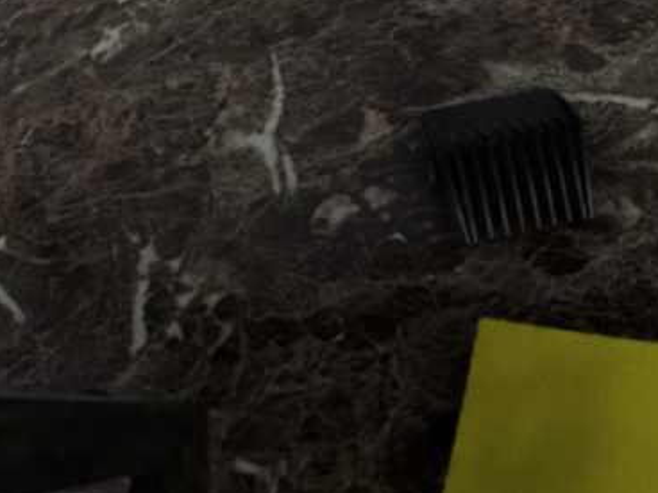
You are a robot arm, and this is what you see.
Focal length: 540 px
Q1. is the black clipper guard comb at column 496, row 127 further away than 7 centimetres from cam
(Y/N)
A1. Y.

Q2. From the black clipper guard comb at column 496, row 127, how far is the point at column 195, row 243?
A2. Roughly 10.5 centimetres.

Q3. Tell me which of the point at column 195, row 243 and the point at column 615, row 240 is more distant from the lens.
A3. The point at column 195, row 243.

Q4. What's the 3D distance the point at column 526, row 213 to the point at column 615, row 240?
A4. Roughly 2.9 centimetres.

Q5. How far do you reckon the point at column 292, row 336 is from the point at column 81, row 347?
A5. Roughly 7.6 centimetres.

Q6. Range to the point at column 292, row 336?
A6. Roughly 15.7 centimetres.

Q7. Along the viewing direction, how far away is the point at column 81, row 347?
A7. Roughly 17.1 centimetres.

